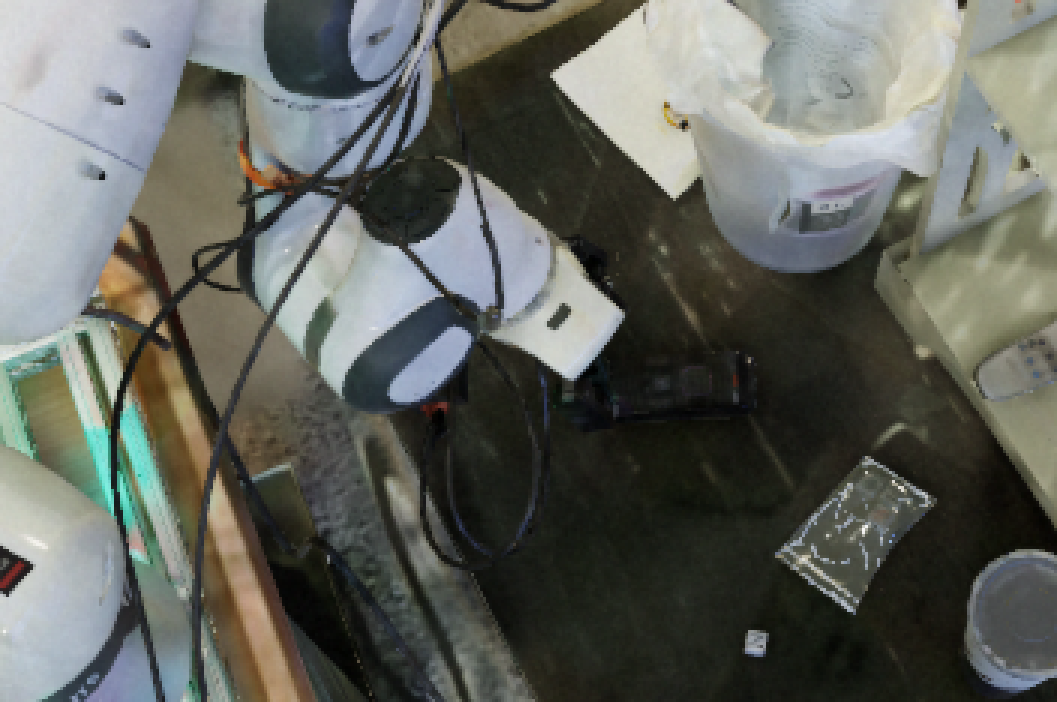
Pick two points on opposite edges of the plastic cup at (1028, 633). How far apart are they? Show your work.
True size ≈ 9.6 cm
Edges: (1028, 549), (1028, 687)
Apparent size = 687 - 549 = 138 px
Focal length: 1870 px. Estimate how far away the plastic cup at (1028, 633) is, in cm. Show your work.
Depth = focal length × true size / apparent size = 1870 × 9.6 / 138 = 130.1 cm
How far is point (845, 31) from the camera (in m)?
1.496
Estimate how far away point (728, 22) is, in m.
1.346
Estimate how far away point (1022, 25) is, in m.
1.226
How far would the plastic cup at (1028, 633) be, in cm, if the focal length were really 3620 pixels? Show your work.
Depth = focal length × true size / apparent size = 3620 × 9.6 / 138 = 251.8 cm
